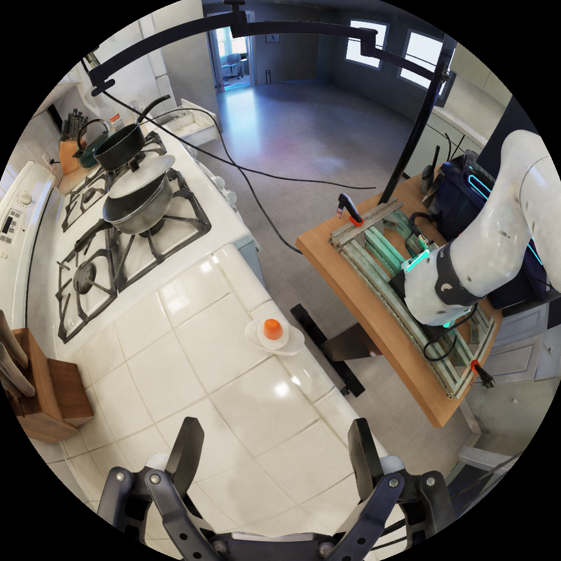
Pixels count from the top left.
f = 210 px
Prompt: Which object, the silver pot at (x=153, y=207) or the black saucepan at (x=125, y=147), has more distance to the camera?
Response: The black saucepan

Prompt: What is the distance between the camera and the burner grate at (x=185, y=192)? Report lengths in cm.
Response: 38 centimeters

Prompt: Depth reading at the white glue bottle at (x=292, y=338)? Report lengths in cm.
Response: 17 centimeters

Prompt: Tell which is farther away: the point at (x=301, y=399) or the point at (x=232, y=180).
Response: The point at (x=232, y=180)

